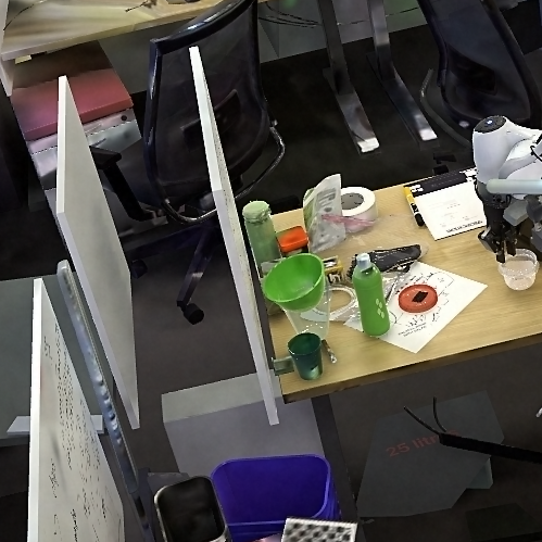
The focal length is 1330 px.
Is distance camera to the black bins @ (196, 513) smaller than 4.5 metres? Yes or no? Yes.
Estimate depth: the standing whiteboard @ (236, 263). Roughly 2.78 metres.
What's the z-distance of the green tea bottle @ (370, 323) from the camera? Roughly 3.03 metres.
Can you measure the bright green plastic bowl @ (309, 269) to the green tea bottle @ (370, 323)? Roughly 0.19 metres.
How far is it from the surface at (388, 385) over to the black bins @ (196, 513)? Roughly 1.40 metres.
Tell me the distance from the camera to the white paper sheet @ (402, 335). Roughly 3.04 metres.
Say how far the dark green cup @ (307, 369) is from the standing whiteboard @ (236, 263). Roughly 0.33 metres.
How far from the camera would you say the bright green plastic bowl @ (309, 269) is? Roughly 3.06 metres.
